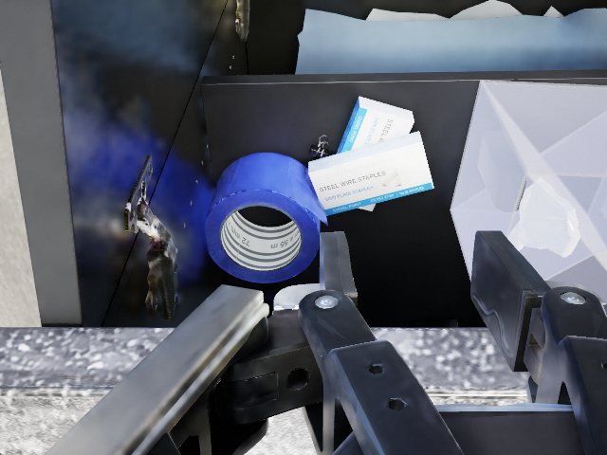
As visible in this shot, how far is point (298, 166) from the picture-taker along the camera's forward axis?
23.94 inches

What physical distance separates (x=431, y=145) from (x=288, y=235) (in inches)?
6.88

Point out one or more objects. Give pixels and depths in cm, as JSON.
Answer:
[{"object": "blue tape roll", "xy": [283, 248], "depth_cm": 63.2}]

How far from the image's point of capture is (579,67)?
85.0 cm

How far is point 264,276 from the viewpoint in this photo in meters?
0.62

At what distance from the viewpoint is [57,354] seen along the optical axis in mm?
258

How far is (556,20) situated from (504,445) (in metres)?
0.86

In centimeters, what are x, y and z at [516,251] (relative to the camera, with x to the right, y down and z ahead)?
(5.4, 0.6, 15.3)

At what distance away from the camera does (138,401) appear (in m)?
0.09

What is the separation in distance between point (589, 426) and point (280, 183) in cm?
49.2

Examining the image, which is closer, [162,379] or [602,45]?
[162,379]

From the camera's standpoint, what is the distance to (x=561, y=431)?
91 mm

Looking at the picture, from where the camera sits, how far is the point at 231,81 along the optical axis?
1.866 ft

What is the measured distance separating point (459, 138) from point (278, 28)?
409 millimetres

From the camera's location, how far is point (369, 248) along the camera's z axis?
0.69 m

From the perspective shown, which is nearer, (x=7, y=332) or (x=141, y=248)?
(x=7, y=332)

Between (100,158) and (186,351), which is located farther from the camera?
(100,158)

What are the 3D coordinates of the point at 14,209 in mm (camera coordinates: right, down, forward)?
(-610, -39, 1273)
